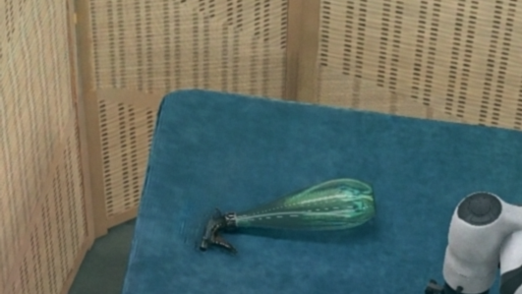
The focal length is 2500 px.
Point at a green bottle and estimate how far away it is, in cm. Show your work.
Location: (290, 210)
Edges: (202, 236), (373, 196)
Apparent span = √((373 − 202)² + (236 − 196)²) = 176 px
True span ≈ 30.7 cm
Distance = focal length × true span / apparent span = 2500 × 30.7 / 176 = 436.1 cm
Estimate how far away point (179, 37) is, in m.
4.970
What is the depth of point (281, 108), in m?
4.596
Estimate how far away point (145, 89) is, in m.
5.034
